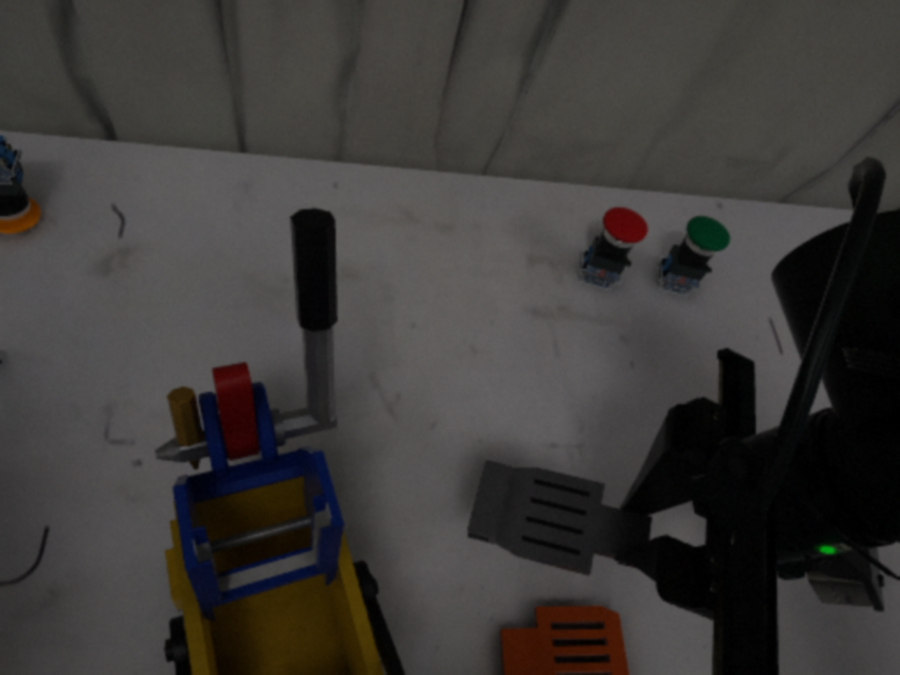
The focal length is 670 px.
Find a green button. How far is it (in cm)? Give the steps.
Pixel: (705, 238)
Endpoints: (667, 291), (715, 219)
Span in pixels = √((715 - 667)² + (291 - 219)²) = 87 px
Physical span ≈ 8.2 cm
Depth = focal length · physical span / span in pixels = 670 · 8.2 / 87 = 63.1 cm
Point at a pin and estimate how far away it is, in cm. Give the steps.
Pixel: (185, 436)
Endpoints: (179, 386), (191, 446)
Span in pixels = √((191 - 179)² + (446 - 386)²) = 61 px
Physical span ≈ 3.1 cm
Depth = focal length · physical span / span in pixels = 670 · 3.1 / 61 = 34.0 cm
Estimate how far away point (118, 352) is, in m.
0.509
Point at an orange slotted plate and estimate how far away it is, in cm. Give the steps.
Pixel: (537, 640)
Endpoints: (501, 639), (624, 639)
Span in pixels = 624 - 501 = 123 px
Physical span ≈ 8.0 cm
Depth = focal length · physical span / span in pixels = 670 · 8.0 / 123 = 43.6 cm
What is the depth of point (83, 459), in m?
0.458
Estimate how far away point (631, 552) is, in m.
0.357
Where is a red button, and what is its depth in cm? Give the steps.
Pixel: (630, 231)
Endpoints: (591, 284), (632, 211)
Span in pixels = √((632 - 591)² + (284 - 211)²) = 84 px
Physical span ≈ 8.0 cm
Depth = focal length · physical span / span in pixels = 670 · 8.0 / 84 = 63.8 cm
